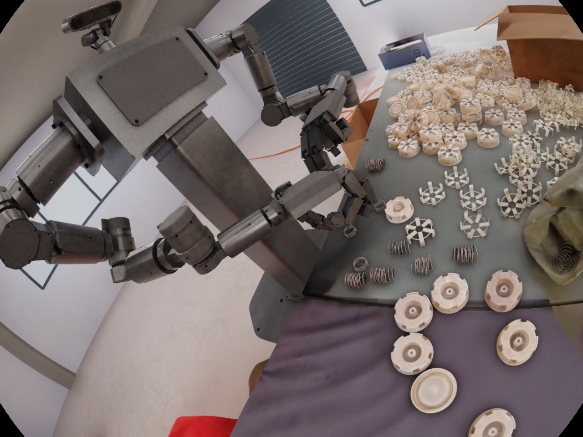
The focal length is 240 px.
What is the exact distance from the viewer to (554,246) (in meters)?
0.209

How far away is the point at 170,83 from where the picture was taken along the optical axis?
38.9cm

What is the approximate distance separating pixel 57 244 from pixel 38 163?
141mm

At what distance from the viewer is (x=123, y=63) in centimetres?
30.3

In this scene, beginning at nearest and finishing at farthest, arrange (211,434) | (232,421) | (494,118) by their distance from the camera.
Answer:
(494,118) → (211,434) → (232,421)

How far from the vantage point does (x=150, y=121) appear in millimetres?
362

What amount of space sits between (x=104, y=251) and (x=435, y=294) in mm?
614

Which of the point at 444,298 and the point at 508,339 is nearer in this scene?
the point at 508,339

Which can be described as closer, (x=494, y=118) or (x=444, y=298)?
(x=444, y=298)

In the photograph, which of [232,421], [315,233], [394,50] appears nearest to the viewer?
[232,421]

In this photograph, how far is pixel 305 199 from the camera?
377mm

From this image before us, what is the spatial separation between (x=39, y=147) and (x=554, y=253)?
0.867m

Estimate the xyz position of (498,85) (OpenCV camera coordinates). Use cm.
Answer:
(72.0, -46.4, 51.0)

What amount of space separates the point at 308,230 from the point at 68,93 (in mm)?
986

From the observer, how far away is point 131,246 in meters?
0.463

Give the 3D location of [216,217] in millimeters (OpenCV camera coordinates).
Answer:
(-189, -2, 579)

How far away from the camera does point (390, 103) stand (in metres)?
0.842

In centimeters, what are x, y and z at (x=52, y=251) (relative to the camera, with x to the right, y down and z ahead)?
(-40.6, 5.6, 25.5)

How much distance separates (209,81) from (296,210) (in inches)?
14.95

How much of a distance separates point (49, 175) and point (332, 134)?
1.808ft

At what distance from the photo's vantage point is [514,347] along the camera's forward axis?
0.186 m

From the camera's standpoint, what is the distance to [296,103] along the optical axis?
66.7cm

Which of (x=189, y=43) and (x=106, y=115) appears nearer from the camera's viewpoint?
(x=106, y=115)
